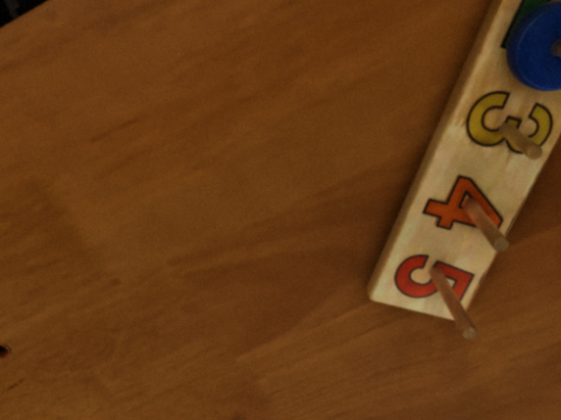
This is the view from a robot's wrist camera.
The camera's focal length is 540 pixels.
- depth at the wooden peg holder at [470, 163]: 272 mm
- camera-to-blue ring at [534, 53] distance: 241 mm
- camera depth of point [48, 371]: 324 mm
- estimated 3D distance, the blue ring at [534, 53] to the wooden peg holder at [470, 163]: 57 mm
